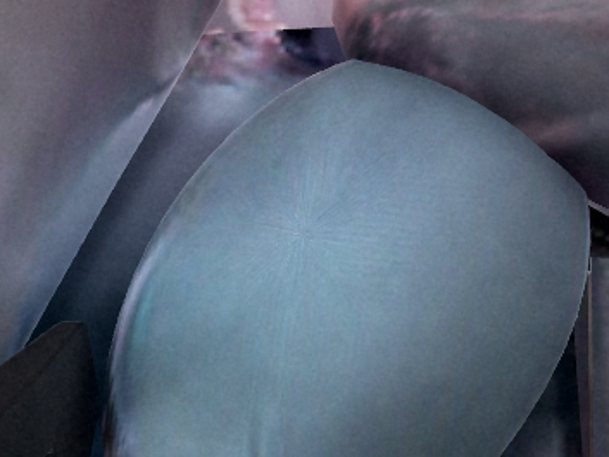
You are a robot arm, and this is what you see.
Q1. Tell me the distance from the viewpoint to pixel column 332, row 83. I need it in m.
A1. The depth is 0.118 metres.

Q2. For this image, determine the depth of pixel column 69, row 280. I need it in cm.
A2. Its depth is about 12.7 centimetres.

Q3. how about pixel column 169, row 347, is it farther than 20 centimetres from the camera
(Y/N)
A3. N.

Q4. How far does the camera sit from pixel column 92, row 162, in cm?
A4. Around 11.0 centimetres.

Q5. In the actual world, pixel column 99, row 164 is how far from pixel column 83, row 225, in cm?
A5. Straight line: 0.9 centimetres.

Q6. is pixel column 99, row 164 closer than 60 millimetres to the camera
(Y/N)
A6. N.

